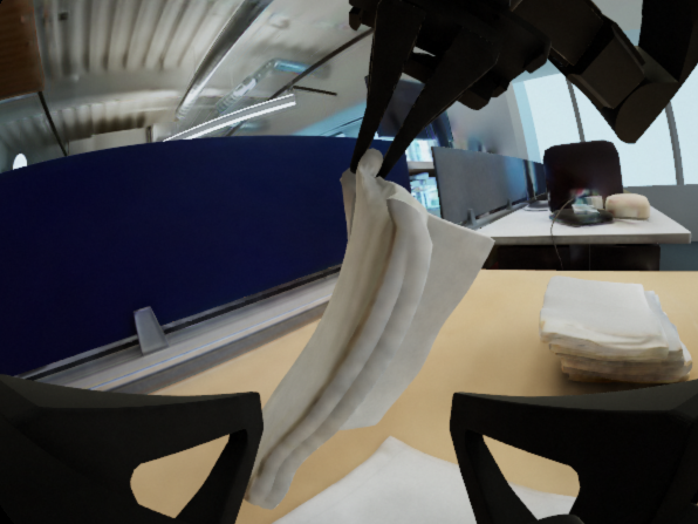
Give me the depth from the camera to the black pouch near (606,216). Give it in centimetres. roughly 76 cm
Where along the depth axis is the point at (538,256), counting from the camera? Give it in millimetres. roughly 1064 mm
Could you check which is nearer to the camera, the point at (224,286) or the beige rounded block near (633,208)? the point at (224,286)
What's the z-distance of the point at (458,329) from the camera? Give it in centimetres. roughly 44 cm
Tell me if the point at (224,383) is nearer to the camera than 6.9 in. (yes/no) no
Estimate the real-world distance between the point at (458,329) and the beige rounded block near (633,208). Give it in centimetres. roughly 88 cm
